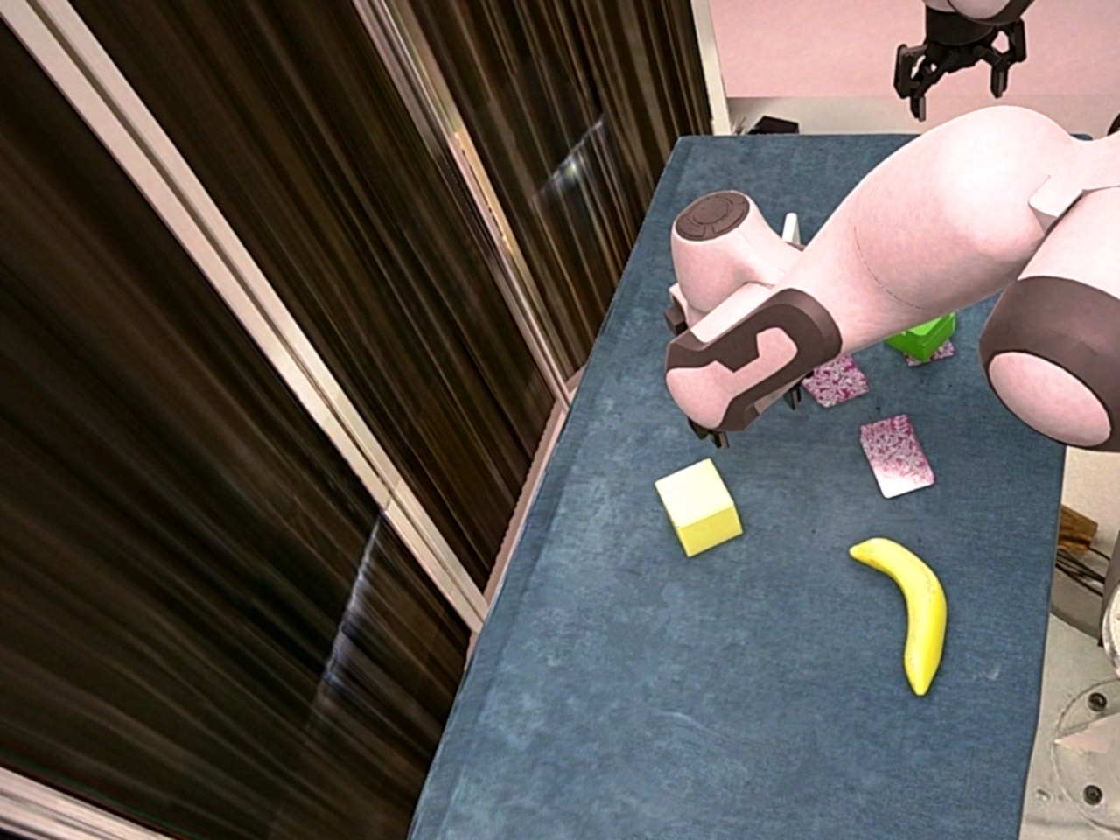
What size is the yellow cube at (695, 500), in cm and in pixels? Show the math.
Real size ≈ 9.6 cm
Edges: (682, 470), (716, 544)
Apparent size = √((716 − 682)² + (544 − 470)²) = 81 px
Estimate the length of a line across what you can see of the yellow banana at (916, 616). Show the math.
Real size ≈ 14.4 cm
Edges: (880, 539), (938, 663)
Apparent size = √((938 − 880)² + (663 − 539)²) = 137 px
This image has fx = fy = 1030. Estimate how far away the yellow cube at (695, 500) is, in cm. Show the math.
Distance = focal length × real size / apparent size = 1030 × 9.6 / 81 = 122.1 cm
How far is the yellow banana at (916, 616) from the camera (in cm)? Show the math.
Distance = focal length × real size / apparent size = 1030 × 14.4 / 137 = 108.3 cm
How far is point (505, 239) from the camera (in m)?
1.90
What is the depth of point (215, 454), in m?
1.19
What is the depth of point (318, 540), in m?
1.41
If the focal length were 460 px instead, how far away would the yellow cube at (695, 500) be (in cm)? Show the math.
Distance = focal length × real size / apparent size = 460 × 9.6 / 81 = 54.5 cm
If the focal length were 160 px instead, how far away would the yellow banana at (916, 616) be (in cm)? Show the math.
Distance = focal length × real size / apparent size = 160 × 14.4 / 137 = 16.8 cm
